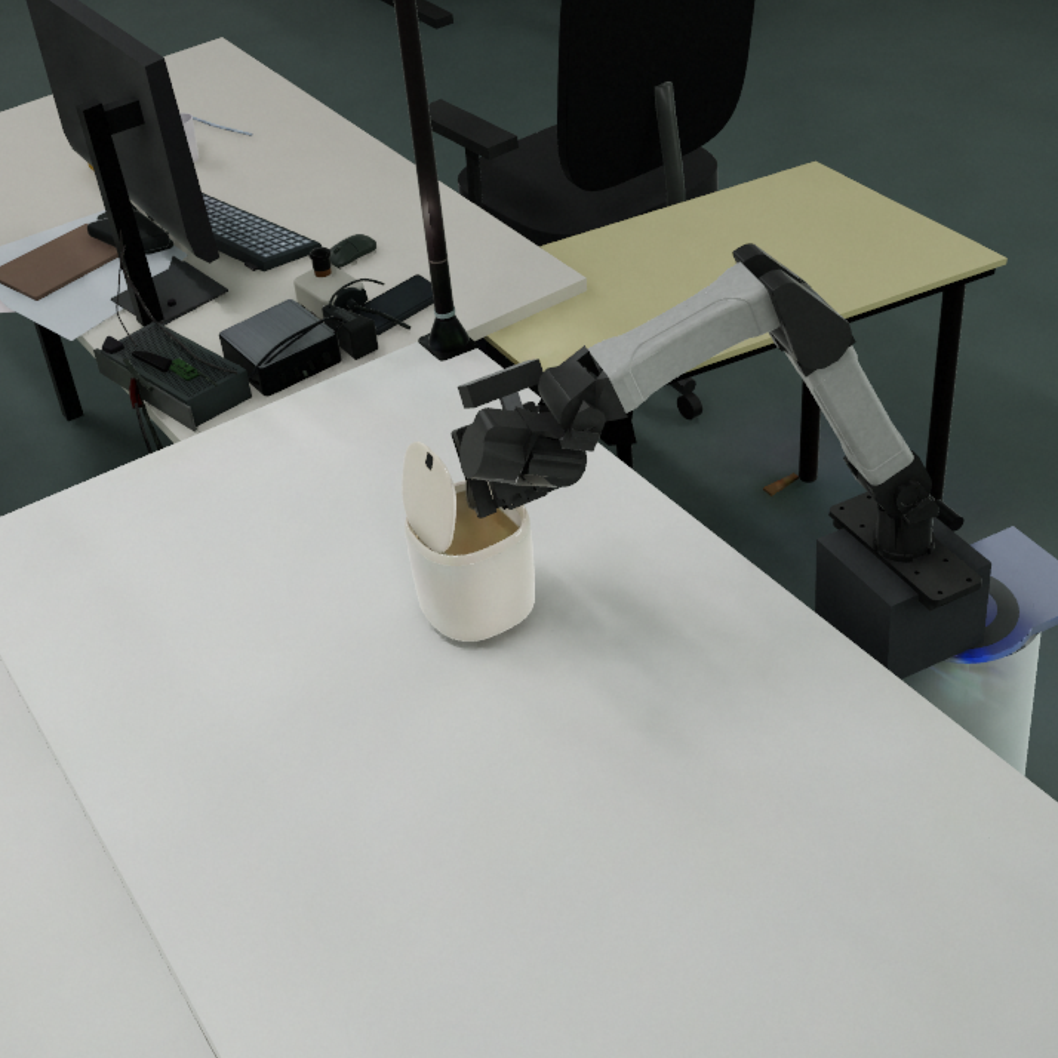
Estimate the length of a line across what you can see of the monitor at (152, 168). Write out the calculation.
True size ≈ 15.4 cm
Edge pixels: (98, 184), (192, 157)
Size in pixels = √((192 - 98)² + (184 - 157)²) = 98 px
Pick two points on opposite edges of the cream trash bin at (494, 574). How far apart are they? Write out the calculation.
True size ≈ 13.9 cm
Edge pixels: (407, 544), (531, 534)
Size in pixels = √((531 - 407)² + (544 - 534)²) = 124 px
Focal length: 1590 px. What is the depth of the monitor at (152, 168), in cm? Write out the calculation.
Distance from the camera = focal length × true size / size in pixels = 1590 × 15.4 / 98 = 249.9 cm
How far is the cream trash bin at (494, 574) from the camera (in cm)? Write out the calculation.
Distance from the camera = focal length × true size / size in pixels = 1590 × 13.9 / 124 = 178.2 cm
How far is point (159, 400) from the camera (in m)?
2.36
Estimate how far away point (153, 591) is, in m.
1.98
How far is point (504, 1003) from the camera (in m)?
1.44
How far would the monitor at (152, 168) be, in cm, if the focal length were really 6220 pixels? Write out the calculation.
Distance from the camera = focal length × true size / size in pixels = 6220 × 15.4 / 98 = 977.4 cm
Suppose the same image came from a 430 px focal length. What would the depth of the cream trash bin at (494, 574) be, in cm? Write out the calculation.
Distance from the camera = focal length × true size / size in pixels = 430 × 13.9 / 124 = 48.2 cm
